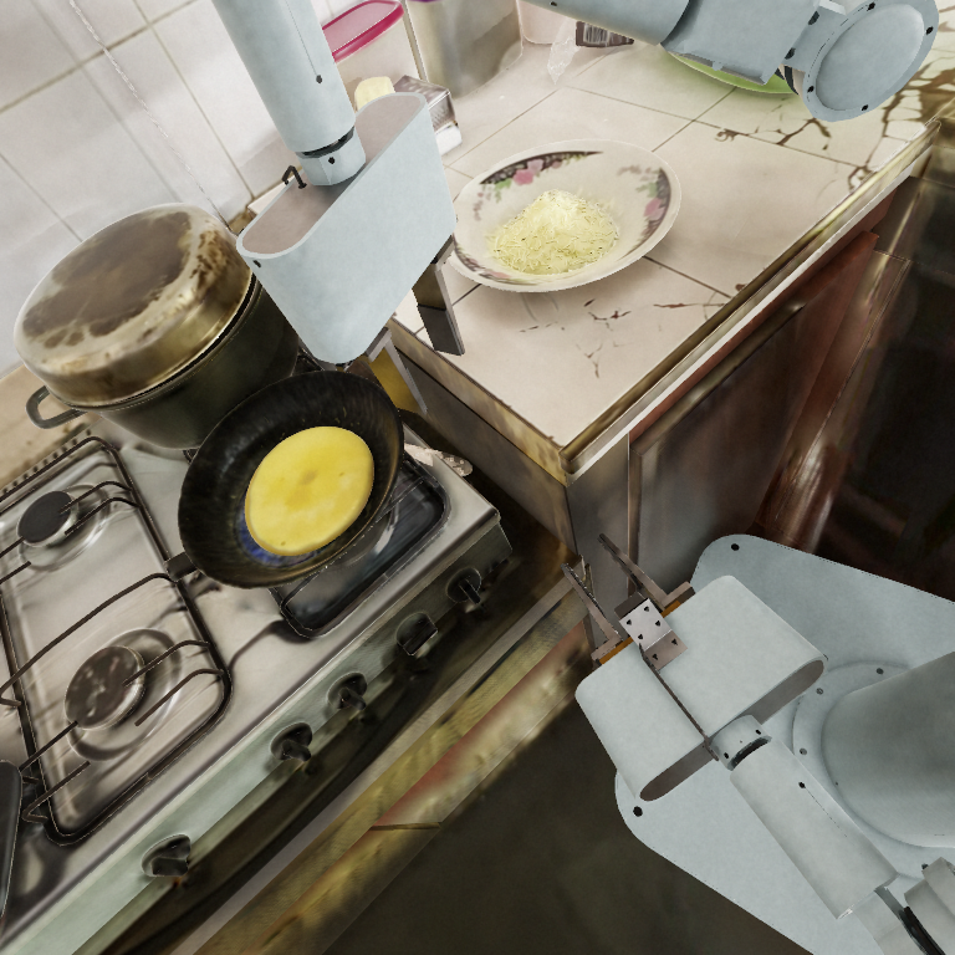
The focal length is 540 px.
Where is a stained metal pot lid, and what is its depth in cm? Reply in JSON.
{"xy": [76, 333], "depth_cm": 49.1}
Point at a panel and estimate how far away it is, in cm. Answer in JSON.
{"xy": [675, 485], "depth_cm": 64.2}
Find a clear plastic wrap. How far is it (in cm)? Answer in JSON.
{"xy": [558, 60], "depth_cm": 71.5}
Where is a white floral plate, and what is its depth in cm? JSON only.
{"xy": [642, 209], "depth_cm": 51.2}
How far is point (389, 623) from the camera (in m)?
0.52
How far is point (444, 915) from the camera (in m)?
1.02
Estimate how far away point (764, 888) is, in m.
0.68
